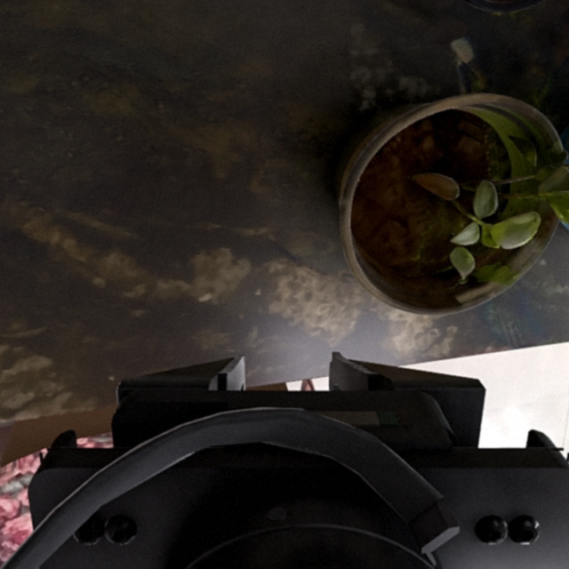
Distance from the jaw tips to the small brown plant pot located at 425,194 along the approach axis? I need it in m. Roughly 0.135 metres
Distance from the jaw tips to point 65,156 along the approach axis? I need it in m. Roughly 0.140 metres
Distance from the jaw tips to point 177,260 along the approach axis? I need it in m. Roughly 0.156 metres
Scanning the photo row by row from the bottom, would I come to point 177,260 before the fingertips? No
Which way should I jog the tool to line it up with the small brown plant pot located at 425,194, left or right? Right
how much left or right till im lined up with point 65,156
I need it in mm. Left: 116 millimetres
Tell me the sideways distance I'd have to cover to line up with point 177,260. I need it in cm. Left: 6.1 centimetres
